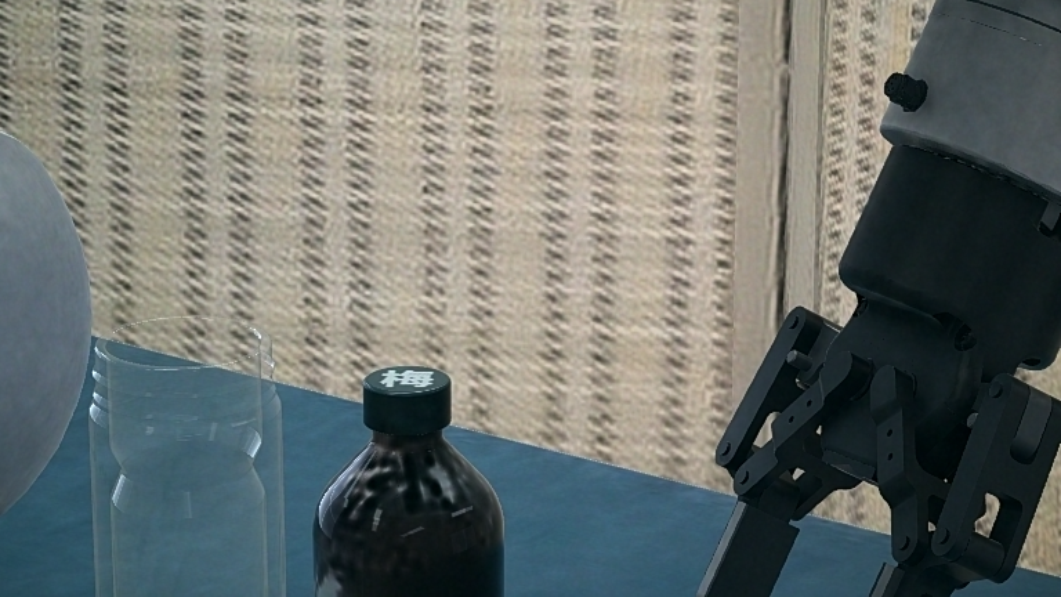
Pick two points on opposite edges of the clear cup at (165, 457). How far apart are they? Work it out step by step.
Physical span ≈ 6.7 cm
Edges: (89, 459), (283, 454)
Span in the image = √((283 - 89)² + (459 - 454)²) = 194 px
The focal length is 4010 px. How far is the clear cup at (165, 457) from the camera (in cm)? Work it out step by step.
Depth = focal length · physical span / span in the image = 4010 · 6.7 / 194 = 138.5 cm
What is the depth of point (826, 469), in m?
1.302
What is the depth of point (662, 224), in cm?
202.7
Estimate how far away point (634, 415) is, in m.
2.062
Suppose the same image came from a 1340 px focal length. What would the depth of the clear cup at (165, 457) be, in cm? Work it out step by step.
Depth = focal length · physical span / span in the image = 1340 · 6.7 / 194 = 46.3 cm
